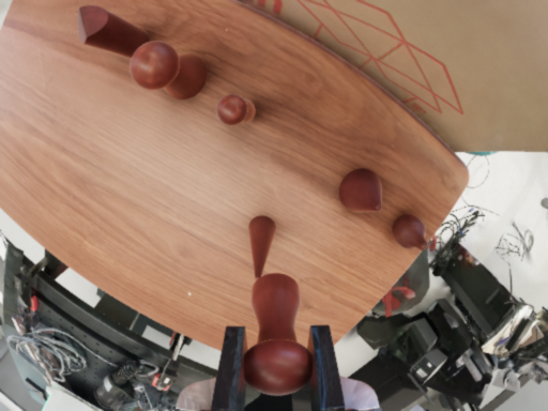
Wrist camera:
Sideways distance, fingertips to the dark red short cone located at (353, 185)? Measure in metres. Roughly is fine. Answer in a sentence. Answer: The lateral offset of the dark red short cone located at (353, 185) from the gripper fingertips is 0.06 metres right.
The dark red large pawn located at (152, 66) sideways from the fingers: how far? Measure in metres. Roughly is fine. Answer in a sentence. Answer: Centering the tool tip on the dark red large pawn located at (152, 66) calls for a sideways translation of 0.07 metres left.
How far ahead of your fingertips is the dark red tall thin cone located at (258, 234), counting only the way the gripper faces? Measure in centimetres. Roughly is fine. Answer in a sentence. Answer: For the fingertips to be even with the dark red tall thin cone located at (258, 234), the arm must advance 11 centimetres.
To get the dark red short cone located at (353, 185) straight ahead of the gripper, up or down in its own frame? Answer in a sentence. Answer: For pointing at the dark red short cone located at (353, 185), the required vertical shift in the tool frame is up.
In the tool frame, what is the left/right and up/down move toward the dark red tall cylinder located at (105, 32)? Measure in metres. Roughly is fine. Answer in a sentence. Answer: To center the dark red tall cylinder located at (105, 32) on the tool axis, the gripper moves 0.11 metres left and 0.15 metres up.
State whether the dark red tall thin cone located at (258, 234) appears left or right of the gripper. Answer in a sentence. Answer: To bring the tool in line with the dark red tall thin cone located at (258, 234), nudge it left.
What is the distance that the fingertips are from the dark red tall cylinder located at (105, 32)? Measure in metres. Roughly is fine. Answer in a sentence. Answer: Right now, the dark red tall cylinder located at (105, 32) is 0.20 metres from the gripper tips.
